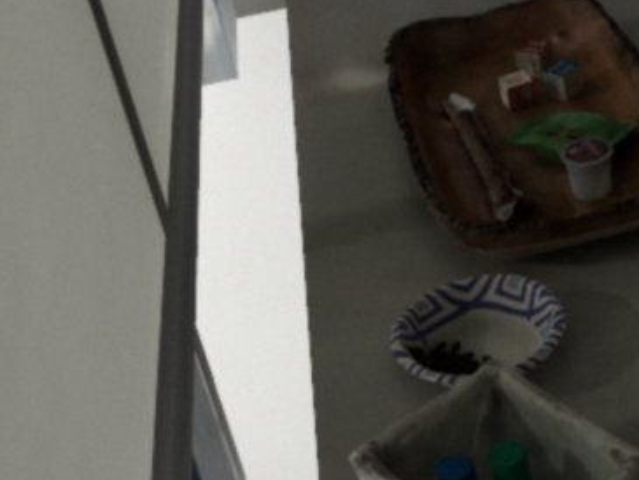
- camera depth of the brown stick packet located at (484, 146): 1.61 metres
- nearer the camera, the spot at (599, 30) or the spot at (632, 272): the spot at (632, 272)
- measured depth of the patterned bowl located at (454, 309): 1.42 metres
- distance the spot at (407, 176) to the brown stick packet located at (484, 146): 0.10 metres
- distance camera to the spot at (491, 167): 1.57 metres
